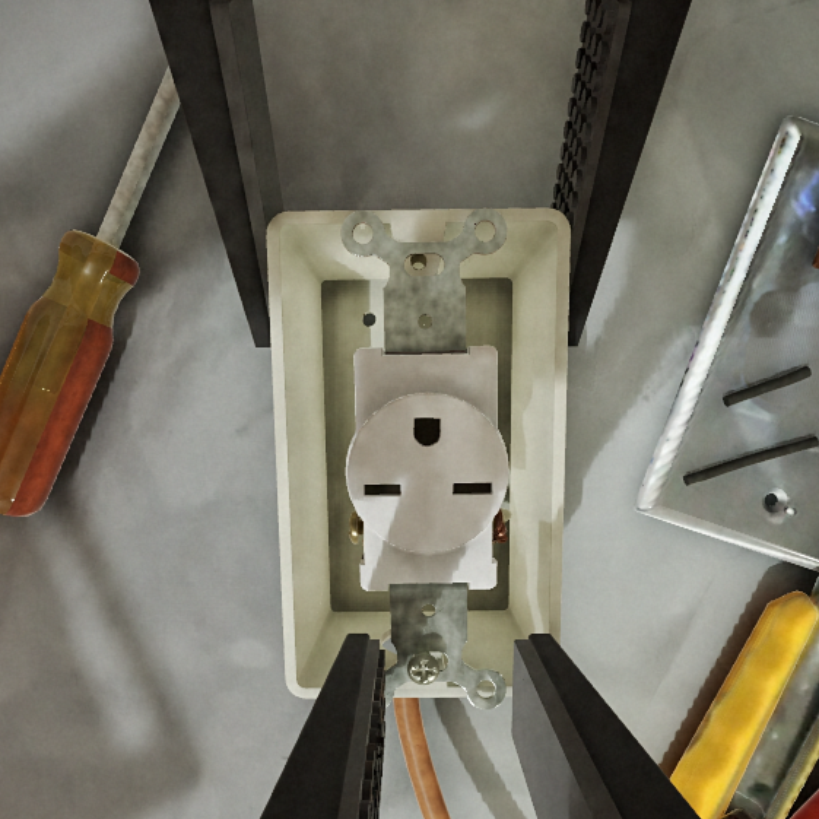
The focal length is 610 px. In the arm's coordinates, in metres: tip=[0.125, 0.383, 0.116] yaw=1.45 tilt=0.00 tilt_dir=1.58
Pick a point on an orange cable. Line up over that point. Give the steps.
Orange cable: pixel (410, 717)
Going straight down, the gripper lands at: (435, 592)
Offset right in the image: about -0.007 m
Offset up in the image: about -0.029 m
Image right, in the arm's axes = (cos(yaw), sin(yaw)) = (cos(1.45), sin(1.45)) = (0.121, 0.993)
Image up, in the arm's axes = (-sin(yaw), cos(yaw)) = (-0.993, 0.121)
Move = offset right * image right + offset up * image up = -0.007 * (0.121, 0.993) + (-0.029) * (-0.993, 0.121) = (0.028, -0.010) m
Target = tip + move = (0.125, 0.383) + (0.028, -0.010) = (0.153, 0.373) m
Length of the move = sqrt(0.028^2 + (-0.010)^2) = 0.030 m
Already lined up (within 0.02 m)? 0.030 >= 0.02, so no
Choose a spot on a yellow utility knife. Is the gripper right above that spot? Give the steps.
Yellow utility knife: pixel (797, 632)
Going straight down, the gripper lands at: (435, 592)
Offset right in the image: about 0.102 m
Offset up in the image: about -0.008 m
Image right, in the arm's axes = (cos(yaw), sin(yaw)) = (cos(1.45), sin(1.45)) = (0.121, 0.993)
Image up, in the arm's axes = (-sin(yaw), cos(yaw)) = (-0.993, 0.121)
Move = offset right * image right + offset up * image up = 0.102 * (0.121, 0.993) + (-0.008) * (-0.993, 0.121) = (0.020, 0.100) m
Target = tip + move = (0.125, 0.383) + (0.020, 0.100) = (0.145, 0.483) m
Length of the move = sqrt(0.020^2 + 0.100^2) = 0.102 m
Lined up (within 0.02 m)? 0.102 >= 0.02, so no
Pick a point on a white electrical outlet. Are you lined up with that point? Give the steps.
White electrical outlet: pixel (444, 470)
Going straight down, the gripper lands at: (435, 592)
Offset right in the image: about -0.001 m
Offset up in the image: about 0.042 m
Image right, in the arm's axes = (cos(yaw), sin(yaw)) = (cos(1.45), sin(1.45)) = (0.121, 0.993)
Image up, in the arm's axes = (-sin(yaw), cos(yaw)) = (-0.993, 0.121)
Move = offset right * image right + offset up * image up = -0.001 * (0.121, 0.993) + 0.042 * (-0.993, 0.121) = (-0.042, 0.004) m
Target = tip + move = (0.125, 0.383) + (-0.042, 0.004) = (0.083, 0.387) m
Length of the move = sqrt((-0.042)^2 + 0.004^2) = 0.042 m
Lined up (within 0.02 m)? 0.042 >= 0.02, so no
